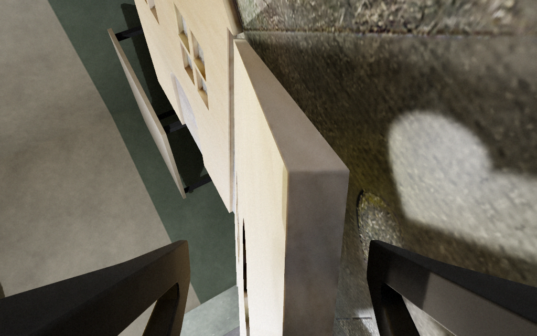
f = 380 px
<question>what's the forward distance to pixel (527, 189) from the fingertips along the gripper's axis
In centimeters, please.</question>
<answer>9.6</answer>
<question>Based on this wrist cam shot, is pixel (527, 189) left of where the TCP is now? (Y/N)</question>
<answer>N</answer>
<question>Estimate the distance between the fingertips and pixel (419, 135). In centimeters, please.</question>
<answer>20.1</answer>
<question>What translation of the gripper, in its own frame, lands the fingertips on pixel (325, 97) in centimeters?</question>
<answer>right: 5.5, up: 0.6, forward: 28.3</answer>
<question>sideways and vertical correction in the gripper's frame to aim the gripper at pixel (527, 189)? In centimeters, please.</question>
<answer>right: 14.6, down: 1.7</answer>
